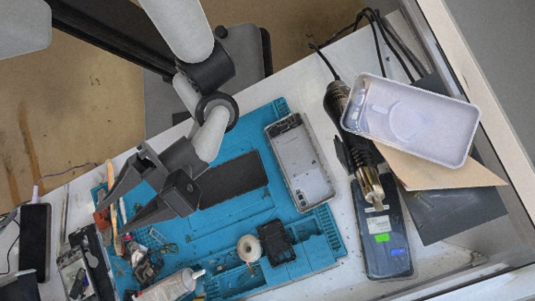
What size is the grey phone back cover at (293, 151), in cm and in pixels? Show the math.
Physical size ≈ 16.8 cm
Edge pixels: (279, 119), (318, 205)
Size in pixels = √((318 - 279)² + (205 - 119)²) = 94 px
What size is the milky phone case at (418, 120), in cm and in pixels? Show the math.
Physical size ≈ 15.2 cm
Edge pixels: (348, 96), (472, 139)
Size in pixels = √((472 - 348)² + (139 - 96)²) = 131 px
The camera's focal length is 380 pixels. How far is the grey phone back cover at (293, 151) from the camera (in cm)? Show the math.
Depth = focal length · physical size / size in pixels = 380 · 16.8 / 94 = 67.9 cm
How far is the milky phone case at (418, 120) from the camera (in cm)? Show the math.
Depth = focal length · physical size / size in pixels = 380 · 15.2 / 131 = 44.1 cm
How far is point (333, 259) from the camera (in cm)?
63.1
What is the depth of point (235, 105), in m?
0.510
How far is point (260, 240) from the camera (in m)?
0.671
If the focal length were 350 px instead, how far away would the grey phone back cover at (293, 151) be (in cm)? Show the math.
Depth = focal length · physical size / size in pixels = 350 · 16.8 / 94 = 62.6 cm
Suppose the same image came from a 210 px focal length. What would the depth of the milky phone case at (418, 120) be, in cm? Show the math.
Depth = focal length · physical size / size in pixels = 210 · 15.2 / 131 = 24.4 cm
